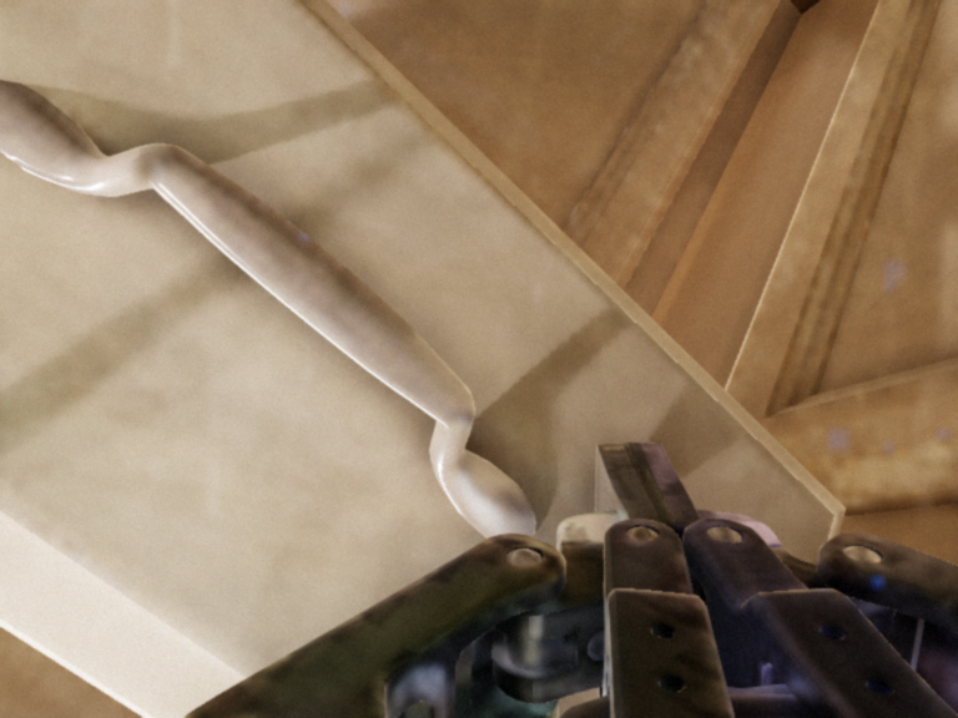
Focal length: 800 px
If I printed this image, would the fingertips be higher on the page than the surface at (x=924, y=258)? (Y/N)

N

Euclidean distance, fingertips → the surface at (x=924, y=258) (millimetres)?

roughly 232 mm

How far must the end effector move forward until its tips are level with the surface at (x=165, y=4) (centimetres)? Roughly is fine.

roughly 1 cm

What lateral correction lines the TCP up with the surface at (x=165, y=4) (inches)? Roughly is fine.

left 4 in

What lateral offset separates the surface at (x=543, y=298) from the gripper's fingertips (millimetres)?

left 17 mm

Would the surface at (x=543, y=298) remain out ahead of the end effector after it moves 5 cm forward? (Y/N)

N

